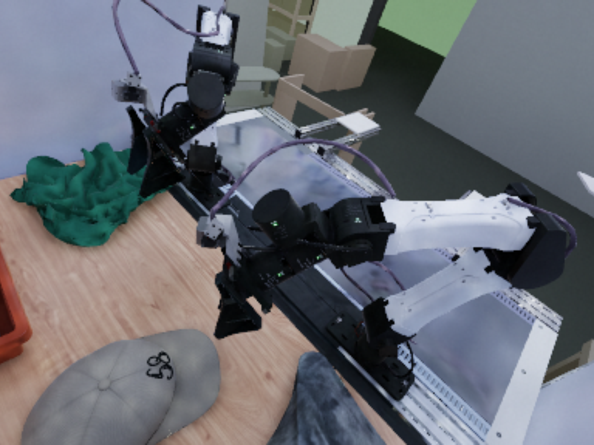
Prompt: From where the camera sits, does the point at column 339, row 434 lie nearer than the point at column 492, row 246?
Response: No.

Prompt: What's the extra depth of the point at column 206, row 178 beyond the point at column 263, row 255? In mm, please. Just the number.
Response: 431

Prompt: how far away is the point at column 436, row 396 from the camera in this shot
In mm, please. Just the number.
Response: 697

